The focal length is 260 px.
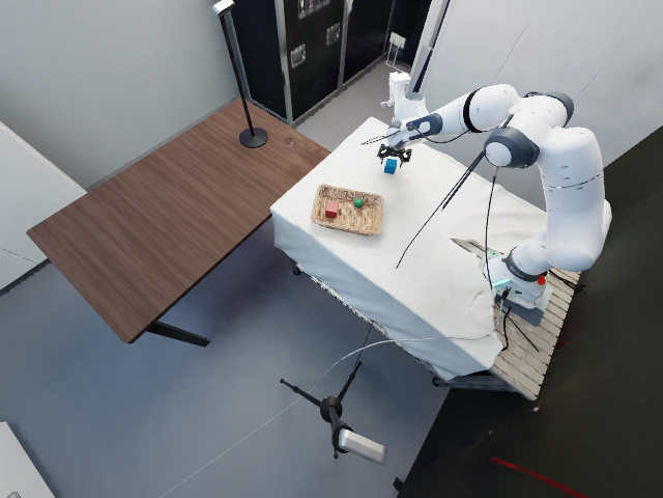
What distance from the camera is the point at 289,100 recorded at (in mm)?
2171

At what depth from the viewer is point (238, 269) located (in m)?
1.805

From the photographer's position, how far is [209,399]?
4.761 ft

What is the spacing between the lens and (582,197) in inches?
24.04

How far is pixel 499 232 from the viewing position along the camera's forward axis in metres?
1.130

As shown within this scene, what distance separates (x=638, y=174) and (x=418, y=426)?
161.5 cm

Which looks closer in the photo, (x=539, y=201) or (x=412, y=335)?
(x=412, y=335)

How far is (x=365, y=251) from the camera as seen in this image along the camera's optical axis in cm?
107.3

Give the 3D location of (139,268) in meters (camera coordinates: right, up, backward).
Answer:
(-0.763, -0.076, -1.027)

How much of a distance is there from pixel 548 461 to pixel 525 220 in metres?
0.901

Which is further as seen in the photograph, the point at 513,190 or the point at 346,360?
the point at 513,190

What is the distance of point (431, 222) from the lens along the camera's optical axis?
3.786ft

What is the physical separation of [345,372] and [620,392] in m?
1.161

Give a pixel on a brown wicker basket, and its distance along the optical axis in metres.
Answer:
(369, 211), 1.158 metres

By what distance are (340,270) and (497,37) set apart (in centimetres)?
145.8

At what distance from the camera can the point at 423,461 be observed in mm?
1255

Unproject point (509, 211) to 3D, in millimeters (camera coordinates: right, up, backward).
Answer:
(814, 173, -1185)

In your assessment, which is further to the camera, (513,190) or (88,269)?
(513,190)
